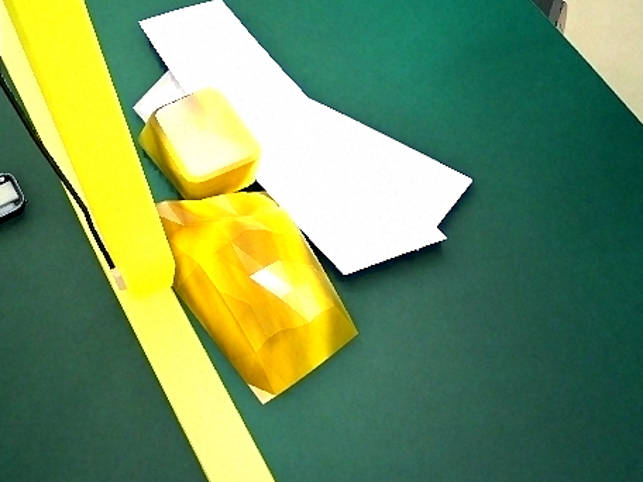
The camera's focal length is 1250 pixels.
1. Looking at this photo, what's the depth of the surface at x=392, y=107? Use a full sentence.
The camera is separated from the surface at x=392, y=107 by 0.909 m.
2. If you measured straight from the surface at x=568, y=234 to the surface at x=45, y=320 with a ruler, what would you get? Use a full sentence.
The Euclidean distance from the surface at x=568, y=234 to the surface at x=45, y=320 measures 0.351 m.
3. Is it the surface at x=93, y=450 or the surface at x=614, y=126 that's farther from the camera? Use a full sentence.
Seen from the camera, of the surface at x=93, y=450 and the surface at x=614, y=126 the further one is the surface at x=614, y=126.
